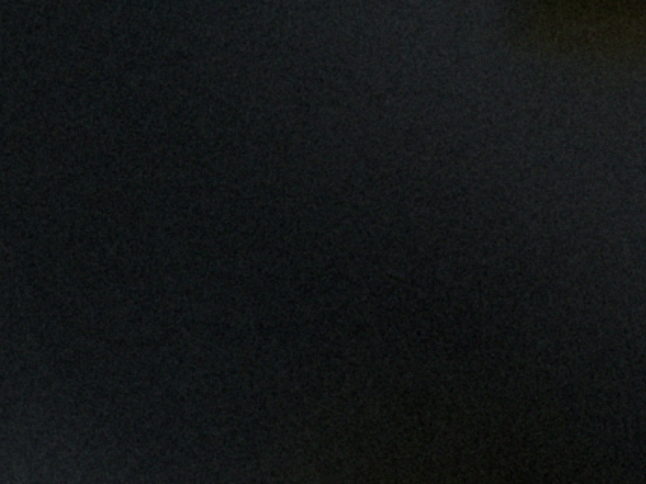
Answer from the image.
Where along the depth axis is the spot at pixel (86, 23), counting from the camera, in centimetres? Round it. 24
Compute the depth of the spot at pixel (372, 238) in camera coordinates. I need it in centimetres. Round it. 24
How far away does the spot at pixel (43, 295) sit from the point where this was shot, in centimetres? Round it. 24
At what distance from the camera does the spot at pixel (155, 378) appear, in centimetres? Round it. 24
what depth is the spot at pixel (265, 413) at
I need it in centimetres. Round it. 24
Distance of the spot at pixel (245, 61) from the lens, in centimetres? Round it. 24
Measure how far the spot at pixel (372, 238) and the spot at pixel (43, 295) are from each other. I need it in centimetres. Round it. 6
